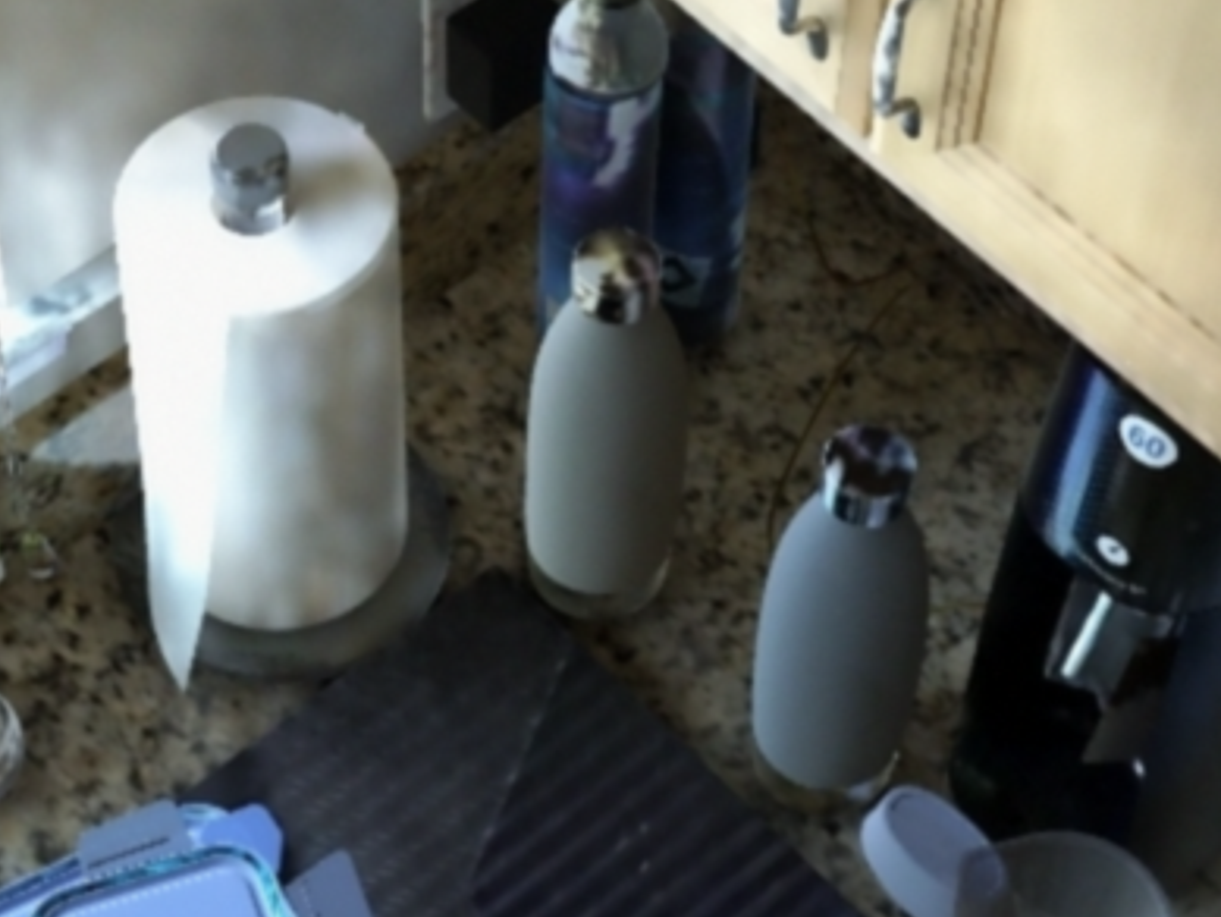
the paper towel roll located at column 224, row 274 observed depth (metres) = 1.86
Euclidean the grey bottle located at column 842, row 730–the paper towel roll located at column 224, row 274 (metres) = 0.39
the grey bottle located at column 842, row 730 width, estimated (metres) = 0.08
